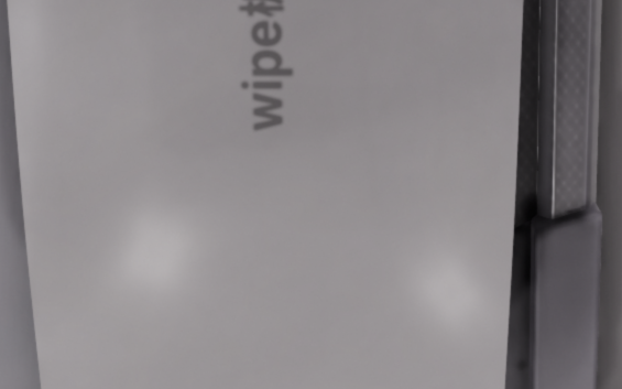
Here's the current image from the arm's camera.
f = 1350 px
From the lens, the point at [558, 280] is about 7.5 inches away.
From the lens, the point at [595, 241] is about 7.5 inches away.
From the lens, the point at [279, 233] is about 6.4 inches away.
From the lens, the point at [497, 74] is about 6.2 inches away.
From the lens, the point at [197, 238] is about 6.4 inches away.
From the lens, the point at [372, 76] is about 6.1 inches away.
